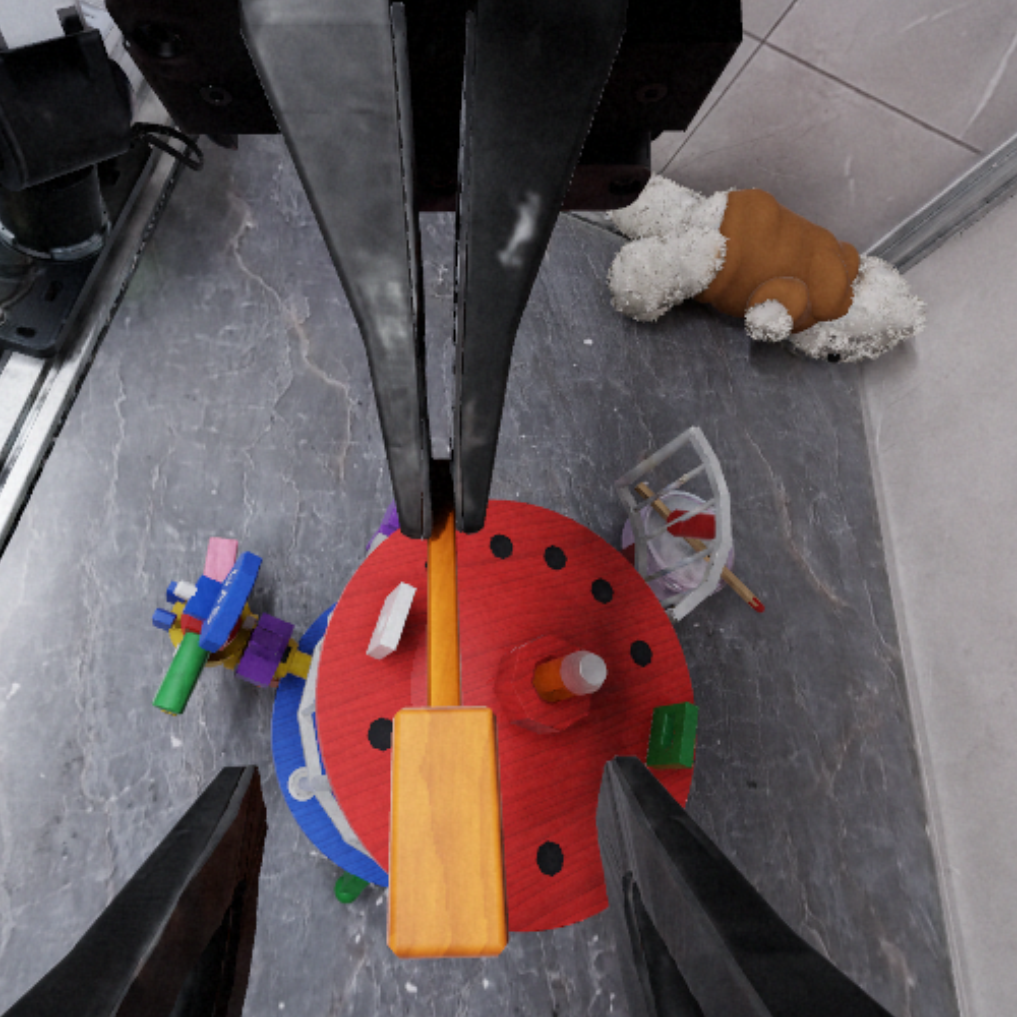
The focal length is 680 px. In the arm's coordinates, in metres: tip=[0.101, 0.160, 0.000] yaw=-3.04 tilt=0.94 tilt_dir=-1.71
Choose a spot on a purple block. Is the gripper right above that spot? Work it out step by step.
Purple block: pixel (267, 635)
Going straight down, the gripper lands at: (416, 802)
Error right in the picture: about -0.005 m
Error up in the picture: about 0.070 m
Picture right, in the arm's axes = (cos(yaw), sin(yaw)) = (cos(-3.04), sin(-3.04)) = (-0.995, -0.101)
Picture up, in the arm's axes = (-sin(yaw), cos(yaw)) = (0.101, -0.995)
Move = error right * picture right + error up * picture up = -0.005 * (-0.995, -0.101) + 0.070 * (0.101, -0.995) = (0.012, -0.069) m
Target = tip + move = (0.101, 0.160) + (0.012, -0.069) = (0.113, 0.091) m
Distance to move = sqrt(0.012^2 + (-0.069)^2) = 0.070 m
Lined up (within 0.02 m)? 0.070 >= 0.02, so no
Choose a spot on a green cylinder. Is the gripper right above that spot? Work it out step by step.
Green cylinder: pixel (177, 692)
Going straight down, the gripper lands at: (416, 802)
Error right in the picture: about -0.042 m
Error up in the picture: about 0.040 m
Picture right, in the arm's axes = (cos(yaw), sin(yaw)) = (cos(-3.04), sin(-3.04)) = (-0.995, -0.101)
Picture up, in the arm's axes = (-sin(yaw), cos(yaw)) = (0.101, -0.995)
Move = error right * picture right + error up * picture up = -0.042 * (-0.995, -0.101) + 0.040 * (0.101, -0.995) = (0.046, -0.036) m
Target = tip + move = (0.101, 0.160) + (0.046, -0.036) = (0.147, 0.124) m
Distance to move = sqrt(0.046^2 + (-0.036)^2) = 0.058 m
Lined up (within 0.02 m)? 0.058 >= 0.02, so no
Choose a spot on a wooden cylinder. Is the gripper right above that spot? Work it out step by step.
Wooden cylinder: pixel (560, 680)
Going straight down, the gripper lands at: (416, 802)
Error right in the picture: about 0.082 m
Error up in the picture: about 0.033 m
Picture right, in the arm's axes = (cos(yaw), sin(yaw)) = (cos(-3.04), sin(-3.04)) = (-0.995, -0.101)
Picture up, in the arm's axes = (-sin(yaw), cos(yaw)) = (0.101, -0.995)
Move = error right * picture right + error up * picture up = 0.082 * (-0.995, -0.101) + 0.033 * (0.101, -0.995) = (-0.078, -0.041) m
Target = tip + move = (0.101, 0.160) + (-0.078, -0.041) = (0.023, 0.119) m
Distance to move = sqrt((-0.078)^2 + (-0.041)^2) = 0.088 m
Lined up (within 0.02 m)? 0.088 >= 0.02, so no
